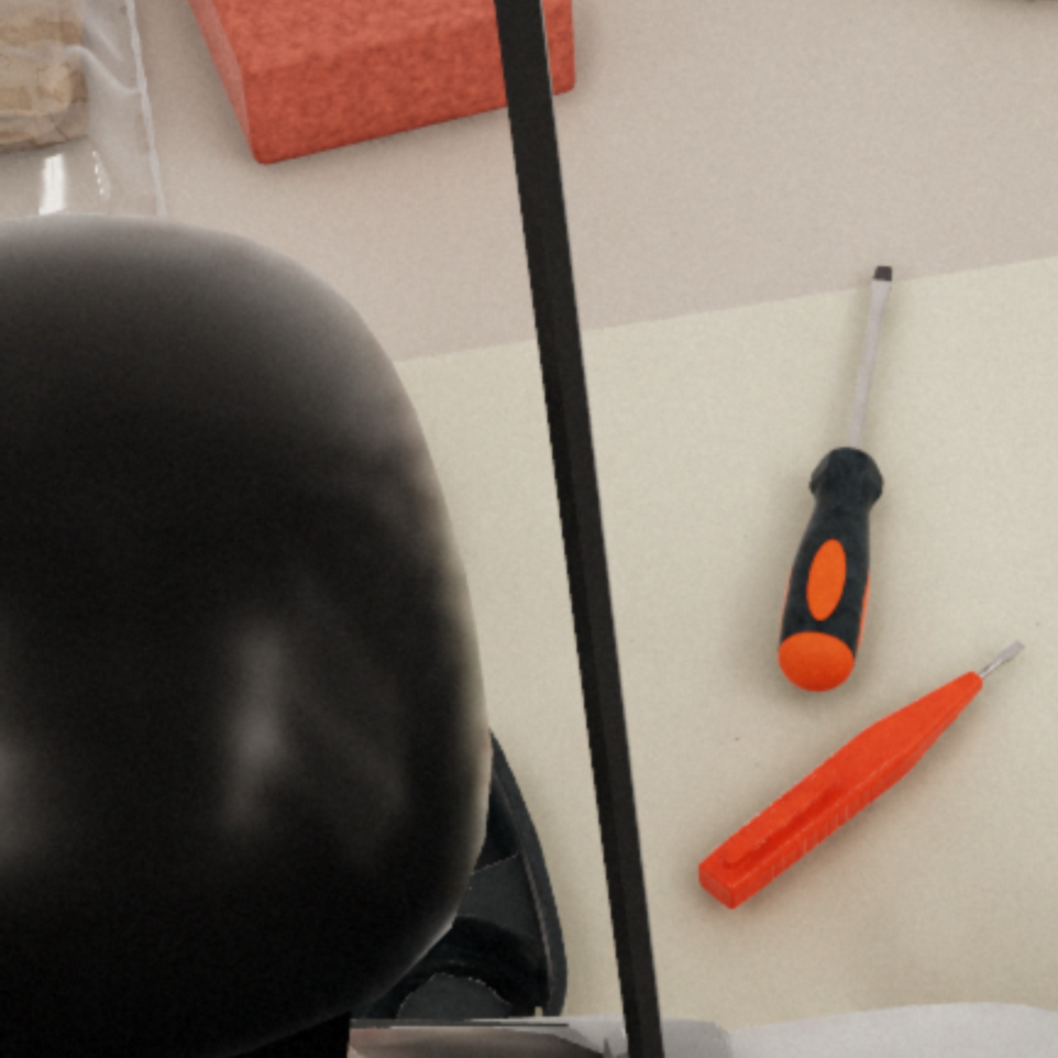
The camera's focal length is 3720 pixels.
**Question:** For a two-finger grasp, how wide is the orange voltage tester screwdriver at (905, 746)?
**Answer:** Approximately 1.8 centimetres.

